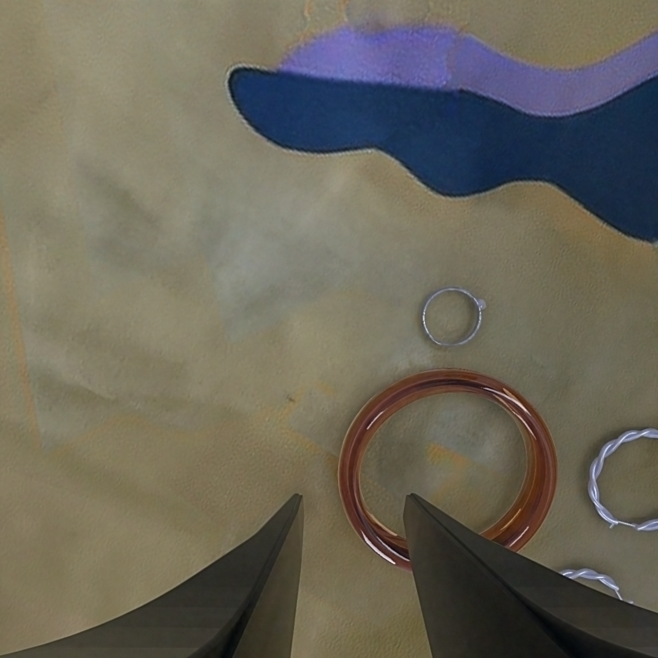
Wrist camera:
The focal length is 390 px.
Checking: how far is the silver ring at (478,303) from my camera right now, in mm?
Approximately 133 mm.
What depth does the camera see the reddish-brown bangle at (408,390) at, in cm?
Close to 12.6 cm.
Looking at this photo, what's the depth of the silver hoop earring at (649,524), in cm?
Around 14.2 cm.
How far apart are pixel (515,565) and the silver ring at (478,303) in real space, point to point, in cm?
roughly 8.7 cm
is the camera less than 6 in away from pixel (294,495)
Yes
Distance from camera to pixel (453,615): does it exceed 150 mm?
No
